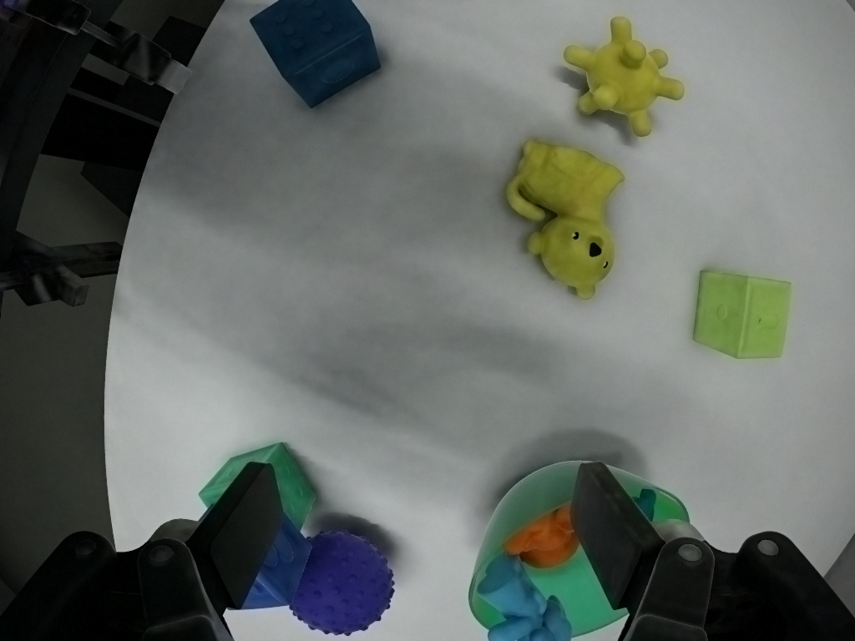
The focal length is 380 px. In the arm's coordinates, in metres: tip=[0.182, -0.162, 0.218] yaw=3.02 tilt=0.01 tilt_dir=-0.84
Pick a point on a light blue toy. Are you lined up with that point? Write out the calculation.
Light blue toy: at (515, 584)
Where the gripper would land: (428, 352)
Gap right in the image ≈ 0.052 m
Gap up in the image ≈ -0.122 m
Image right, in the arm's axes = (cos(yaw), sin(yaw)) = (cos(3.02), sin(3.02)) = (-0.993, 0.121)
Image up, in the arm's axes = (-sin(yaw), cos(yaw)) = (-0.121, -0.993)
Move = gap right × image right + gap up × image up = 0.052 × (-0.993, 0.121) + (-0.122) × (-0.121, -0.993) = (-0.037, 0.127) m
Target = tip + move = (0.182, -0.162) + (-0.037, 0.127) = (0.145, -0.035) m
Length of the move = √((-0.037)² + 0.127²) = 0.132 m
Lined up (within 0.02 m)? 0.132 ≥ 0.02, so no
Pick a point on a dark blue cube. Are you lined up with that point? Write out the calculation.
Dark blue cube: at (317, 71)
Where the gripper would land: (428, 352)
Gap right in the image ≈ -0.061 m
Gap up in the image ≈ 0.172 m
Image right, in the arm's axes = (cos(yaw), sin(yaw)) = (cos(3.02), sin(3.02)) = (-0.993, 0.121)
Image up, in the arm's axes = (-sin(yaw), cos(yaw)) = (-0.121, -0.993)
Move = gap right × image right + gap up × image up = -0.061 × (-0.993, 0.121) + 0.172 × (-0.121, -0.993) = (0.040, -0.178) m
Target = tip + move = (0.182, -0.162) + (0.040, -0.178) = (0.222, -0.340) m
Length of the move = √(0.040² + (-0.178)²) = 0.182 m
Lined up (within 0.02 m)? 0.182 ≥ 0.02, so no
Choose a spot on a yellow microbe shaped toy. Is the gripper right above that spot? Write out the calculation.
Yellow microbe shaped toy: at (624, 58)
Where the gripper would land: (428, 352)
Gap right in the image ≈ 0.107 m
Gap up in the image ≈ 0.177 m
Image right, in the arm's axes = (cos(yaw), sin(yaw)) = (cos(3.02), sin(3.02)) = (-0.993, 0.121)
Image up, in the arm's axes = (-sin(yaw), cos(yaw)) = (-0.121, -0.993)
Move = gap right × image right + gap up × image up = 0.107 × (-0.993, 0.121) + 0.177 × (-0.121, -0.993) = (-0.128, -0.163) m
Target = tip + move = (0.182, -0.162) + (-0.128, -0.163) = (0.054, -0.325) m
Length of the move = √((-0.128)² + (-0.163)²) = 0.207 m
Lined up (within 0.02 m)? 0.207 ≥ 0.02, so no
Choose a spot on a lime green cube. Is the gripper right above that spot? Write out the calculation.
Lime green cube: at (739, 331)
Where the gripper would land: (428, 352)
Gap right in the image ≈ 0.202 m
Gap up in the image ≈ 0.024 m
Image right, in the arm's axes = (cos(yaw), sin(yaw)) = (cos(3.02), sin(3.02)) = (-0.993, 0.121)
Image up, in the arm's axes = (-sin(yaw), cos(yaw)) = (-0.121, -0.993)
Move = gap right × image right + gap up × image up = 0.202 × (-0.993, 0.121) + 0.024 × (-0.121, -0.993) = (-0.203, 0.001) m
Target = tip + move = (0.182, -0.162) + (-0.203, 0.001) = (-0.021, -0.161) m
Length of the move = √((-0.203)² + 0.001²) = 0.203 m
Lined up (within 0.02 m)? 0.203 ≥ 0.02, so no
